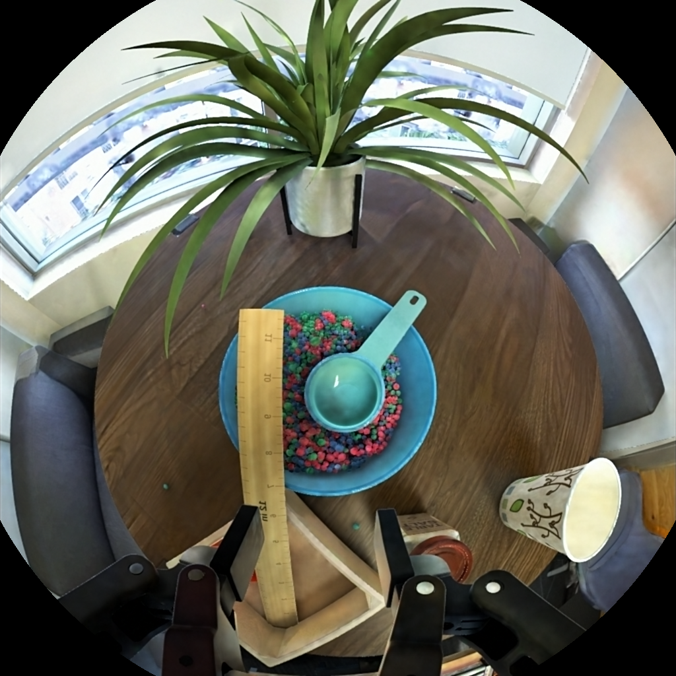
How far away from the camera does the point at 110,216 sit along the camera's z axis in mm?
146

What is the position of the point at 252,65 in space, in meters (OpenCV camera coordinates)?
(-0.059, -0.188, 0.105)

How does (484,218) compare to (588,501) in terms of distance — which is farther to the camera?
(484,218)

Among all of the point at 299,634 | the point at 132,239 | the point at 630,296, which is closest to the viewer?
the point at 299,634

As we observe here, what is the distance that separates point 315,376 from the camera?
0.210 metres

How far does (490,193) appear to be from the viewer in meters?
0.925

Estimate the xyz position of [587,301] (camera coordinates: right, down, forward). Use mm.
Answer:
(1147, -169, 826)

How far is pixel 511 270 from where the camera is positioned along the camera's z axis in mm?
343

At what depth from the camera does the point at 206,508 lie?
205mm

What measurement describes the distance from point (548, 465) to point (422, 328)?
0.238 m

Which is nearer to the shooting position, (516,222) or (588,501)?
(588,501)

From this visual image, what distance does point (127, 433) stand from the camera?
0.231m

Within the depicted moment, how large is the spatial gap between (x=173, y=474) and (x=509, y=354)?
41.4 centimetres

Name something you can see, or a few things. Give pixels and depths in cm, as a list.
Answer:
- yellow wooden ruler (280, 606): 14.5 cm
- potted green plant (314, 175): 12.4 cm
- paper cup (583, 507): 13.7 cm
- teal measuring scoop (337, 388): 22.7 cm

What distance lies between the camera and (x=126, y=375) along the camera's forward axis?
26.2 cm

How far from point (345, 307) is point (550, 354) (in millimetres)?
294

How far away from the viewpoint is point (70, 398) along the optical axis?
2.285ft

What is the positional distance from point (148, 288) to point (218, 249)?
123 millimetres
